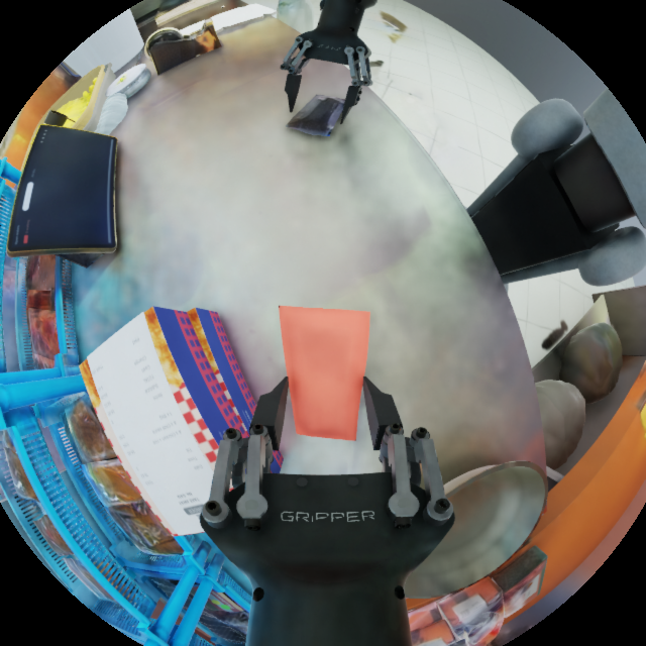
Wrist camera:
Operator: I'd like to know which is nearer the camera: the blue plastic rack located at (56, 394) or the black tablet located at (69, 187).
Robot: blue plastic rack
Operator: For this image, is the camera closer to the spot at pixel (380, 289) or not, when compared with the snack box located at (163, 447)? (Y/N)
Robot: N.
Operator: Checking: how far is the spot at pixel (166, 289) from my camera right now, in millimeters? Number only.
Robot: 262
Operator: Distance from camera to the spot at pixel (313, 346): does it exceed 100 millimetres? (Y/N)
Robot: Y.
Operator: Is it more than 600 millimetres from the camera to the spot at pixel (166, 153)? (Y/N)
Robot: N.
Operator: Checking: how far is the spot at pixel (243, 305) from my camera right now, in millimeters? Number only.
Robot: 262
